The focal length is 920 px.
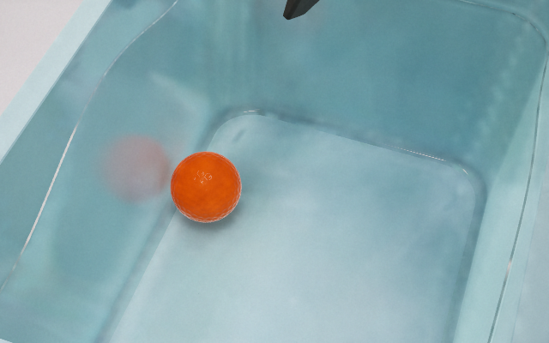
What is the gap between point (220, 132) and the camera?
62.0 centimetres

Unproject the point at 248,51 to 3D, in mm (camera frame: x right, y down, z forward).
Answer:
(-17, -77, 598)

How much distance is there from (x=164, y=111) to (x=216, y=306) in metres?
0.117

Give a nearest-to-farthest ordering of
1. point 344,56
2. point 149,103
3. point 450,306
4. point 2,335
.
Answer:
point 2,335, point 149,103, point 450,306, point 344,56

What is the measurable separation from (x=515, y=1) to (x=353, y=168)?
15.5cm

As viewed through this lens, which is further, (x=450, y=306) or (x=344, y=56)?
(x=344, y=56)

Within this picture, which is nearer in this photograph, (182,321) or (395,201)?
(182,321)

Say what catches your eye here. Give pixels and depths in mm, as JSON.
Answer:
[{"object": "orange golf ball", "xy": [215, 184], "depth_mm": 543}]

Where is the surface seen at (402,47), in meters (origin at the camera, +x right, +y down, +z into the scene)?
(0.077, -0.075, 0.557)

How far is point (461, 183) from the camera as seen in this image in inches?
23.54

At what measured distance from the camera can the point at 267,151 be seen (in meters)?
0.611

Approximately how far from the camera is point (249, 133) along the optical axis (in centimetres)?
62.0

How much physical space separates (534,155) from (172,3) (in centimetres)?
21.2

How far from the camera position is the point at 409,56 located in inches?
22.06

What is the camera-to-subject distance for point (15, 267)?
401mm

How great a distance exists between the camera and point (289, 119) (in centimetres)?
62.8

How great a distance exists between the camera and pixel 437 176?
23.69 inches

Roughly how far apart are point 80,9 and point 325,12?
17.9 centimetres
